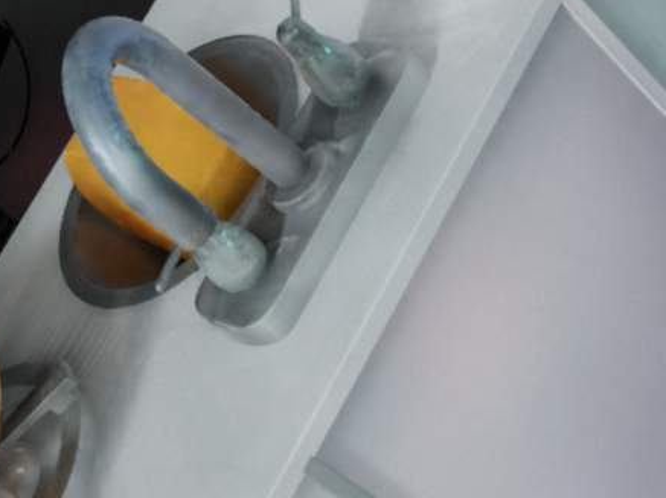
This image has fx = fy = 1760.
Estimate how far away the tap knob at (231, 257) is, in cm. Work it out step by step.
Actual size ≈ 2.7 cm
Opposite edges: (211, 280), (252, 234)
Apparent size = sqrt((252 - 211)^2 + (280 - 234)^2) = 62 px
Depth = focal length * actual size / apparent size = 1760 * 2.7 / 62 = 76.6 cm
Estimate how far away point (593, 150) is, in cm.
82.8
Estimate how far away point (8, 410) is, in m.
0.89
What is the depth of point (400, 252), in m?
0.76
